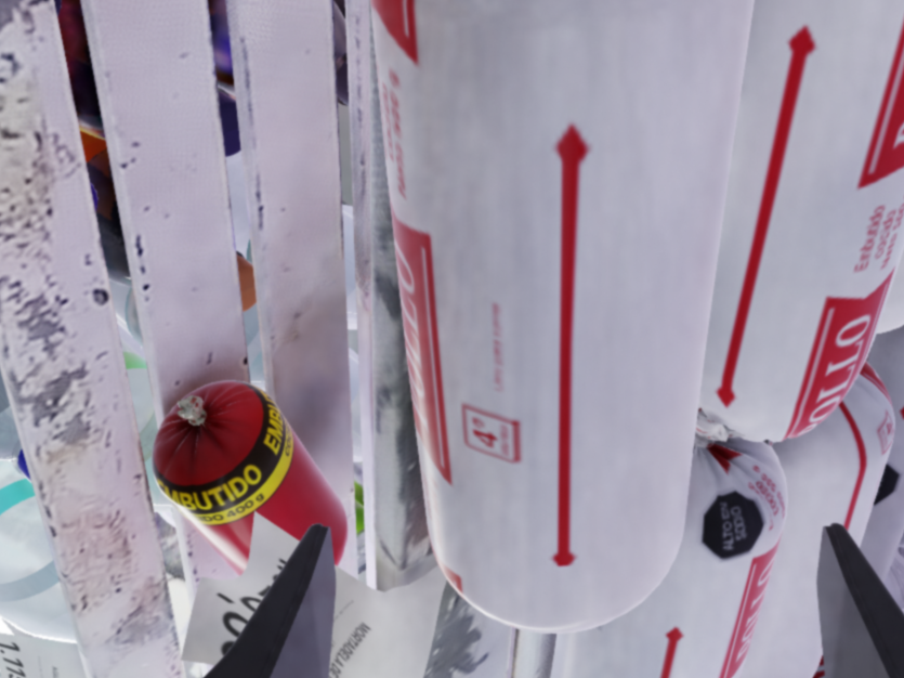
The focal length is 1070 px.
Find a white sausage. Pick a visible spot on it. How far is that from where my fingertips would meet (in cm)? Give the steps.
Where the fingertips would meet: pixel (577, 554), depth ~ 16.5 cm
White sausage: pixel (558, 513), depth ~ 21.2 cm
Ahead = object depth - fingertip depth = 21.2 - 16.5 = 4.7 cm
Right of the fingertips ~ -0.3 cm
Down from the fingertips ~ 0.3 cm
Straight-line distance = sqrt(ahead**2 + right**2 + down**2) = sqrt(4.7**2 + (-0.3)**2 + 0.3**2) = 4.7 cm
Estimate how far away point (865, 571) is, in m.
0.151
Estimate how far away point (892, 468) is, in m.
0.409
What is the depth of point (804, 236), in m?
0.248
